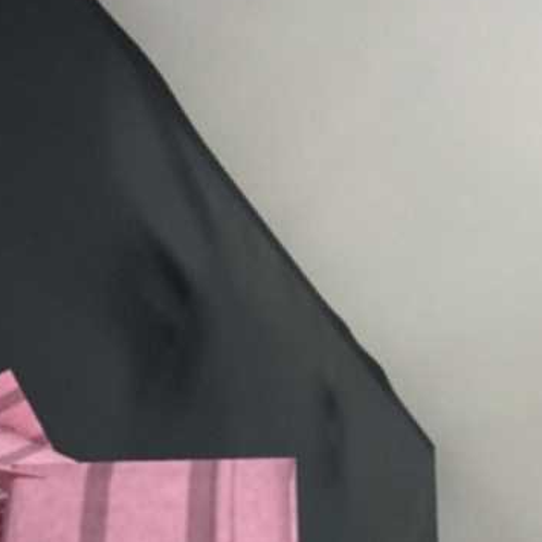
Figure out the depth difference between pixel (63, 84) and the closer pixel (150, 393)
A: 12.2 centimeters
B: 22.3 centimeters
A
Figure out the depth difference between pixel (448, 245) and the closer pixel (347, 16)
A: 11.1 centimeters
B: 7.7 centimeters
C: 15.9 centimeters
C
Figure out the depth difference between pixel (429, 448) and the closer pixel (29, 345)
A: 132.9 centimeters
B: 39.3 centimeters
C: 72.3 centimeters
C
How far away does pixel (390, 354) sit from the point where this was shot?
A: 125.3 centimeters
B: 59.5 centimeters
A
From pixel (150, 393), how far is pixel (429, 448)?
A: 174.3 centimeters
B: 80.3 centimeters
B
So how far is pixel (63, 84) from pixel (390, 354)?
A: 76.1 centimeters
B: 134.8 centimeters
A
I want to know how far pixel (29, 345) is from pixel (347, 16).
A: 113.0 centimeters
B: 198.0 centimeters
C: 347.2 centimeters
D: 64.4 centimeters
D
